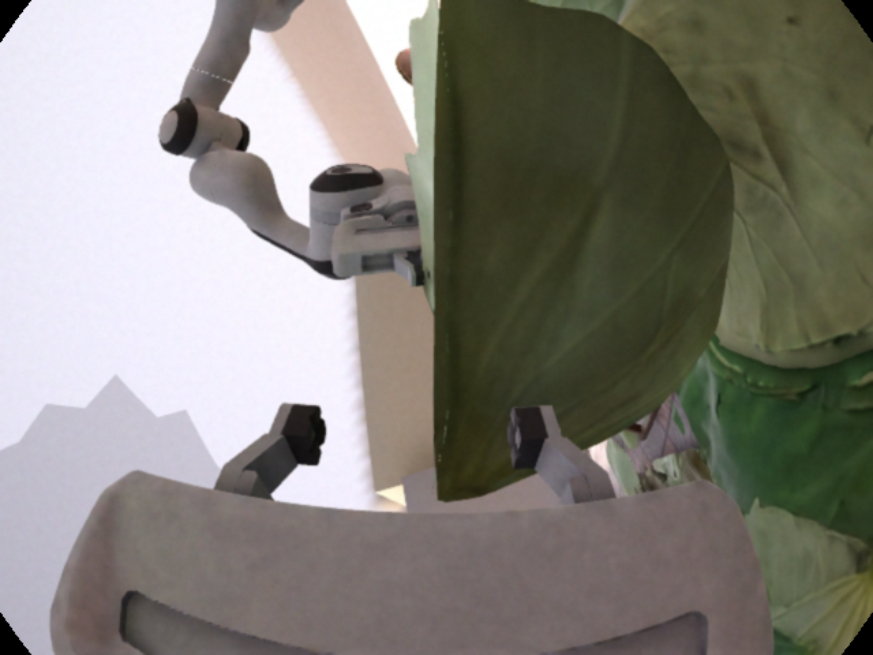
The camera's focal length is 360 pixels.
The forward distance from the fingertips along the tool axis to the point at 489,105 is 0.06m.
Measured along the approach axis, the fingertips are short of the point at 636,92 by 0.06m.
Measured along the approach axis, the fingertips are short of the point at 660,62 by 0.06m.
